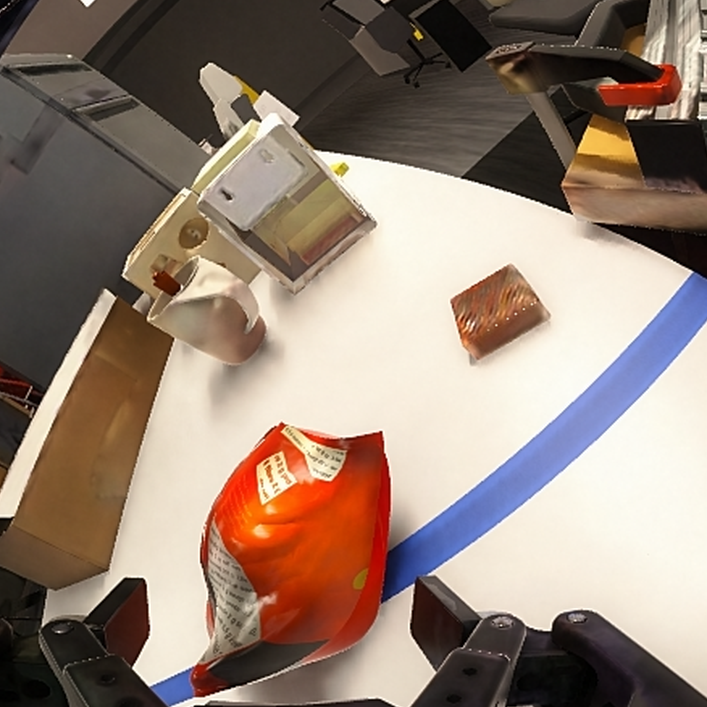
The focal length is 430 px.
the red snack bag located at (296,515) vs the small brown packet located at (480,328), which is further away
The small brown packet.
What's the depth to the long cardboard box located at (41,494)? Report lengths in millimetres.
Around 348 mm.
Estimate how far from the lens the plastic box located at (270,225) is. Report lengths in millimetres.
Around 404 mm.
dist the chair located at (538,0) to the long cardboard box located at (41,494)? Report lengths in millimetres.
Around 2014 mm.
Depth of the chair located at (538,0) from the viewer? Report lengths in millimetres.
Around 1180 mm.
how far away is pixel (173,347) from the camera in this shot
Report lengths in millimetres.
Around 643 mm.
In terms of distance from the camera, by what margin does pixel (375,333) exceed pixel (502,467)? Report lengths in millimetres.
Around 127 mm.
